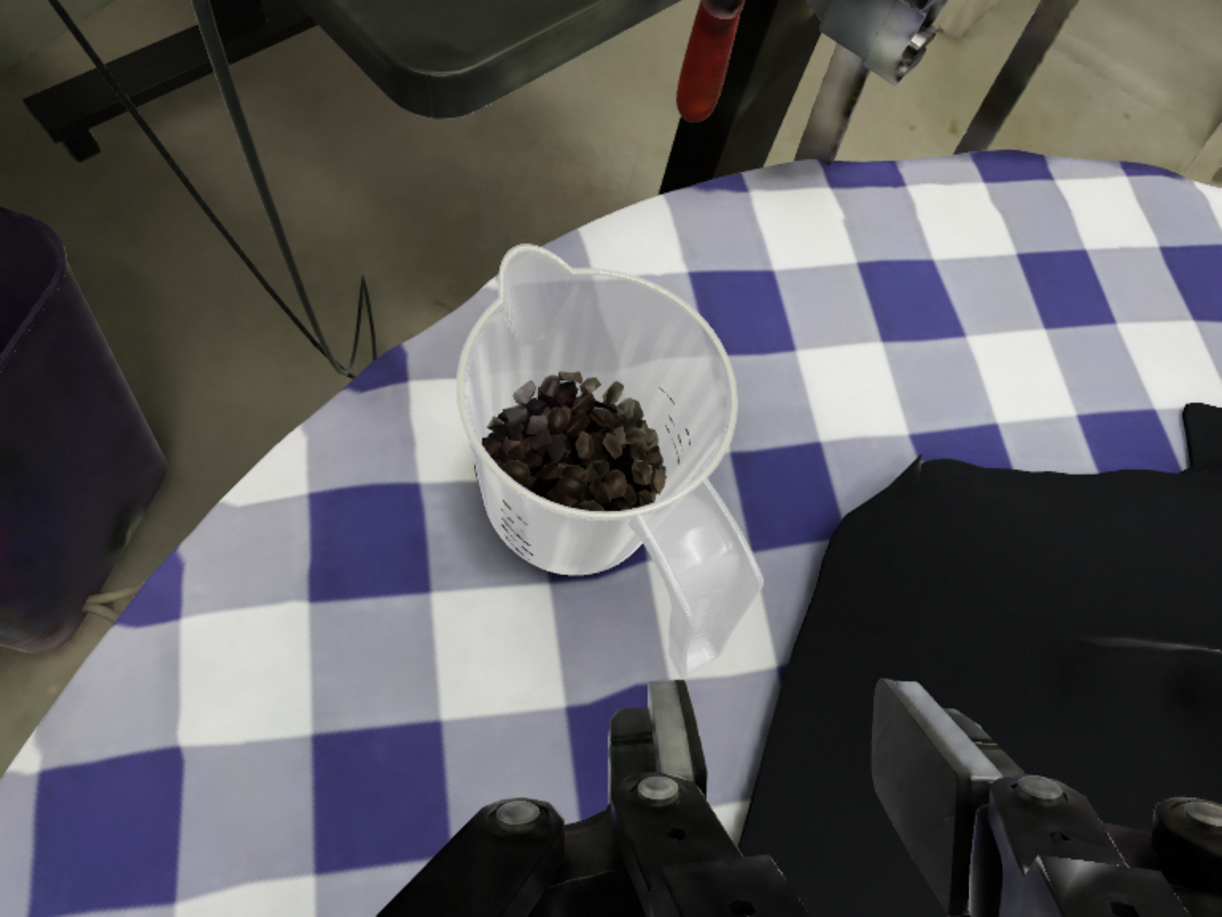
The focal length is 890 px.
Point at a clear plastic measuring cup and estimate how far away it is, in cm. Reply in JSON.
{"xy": [549, 330], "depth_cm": 29.9}
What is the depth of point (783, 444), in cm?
36.2
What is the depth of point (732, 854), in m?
0.103
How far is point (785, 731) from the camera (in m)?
0.307
